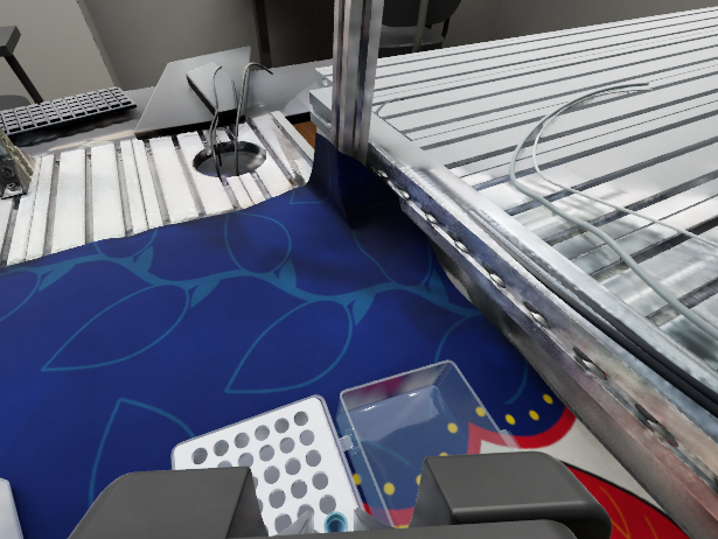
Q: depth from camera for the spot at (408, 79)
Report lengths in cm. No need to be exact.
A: 50 cm.
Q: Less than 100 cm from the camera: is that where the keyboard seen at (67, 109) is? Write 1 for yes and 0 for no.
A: 1
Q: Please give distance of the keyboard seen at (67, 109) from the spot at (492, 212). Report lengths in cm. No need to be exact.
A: 68 cm.
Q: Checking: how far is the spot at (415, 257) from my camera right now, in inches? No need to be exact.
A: 13 in.
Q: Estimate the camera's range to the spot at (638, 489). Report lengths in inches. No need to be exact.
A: 9 in.
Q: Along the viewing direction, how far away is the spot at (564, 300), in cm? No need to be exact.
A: 22 cm.
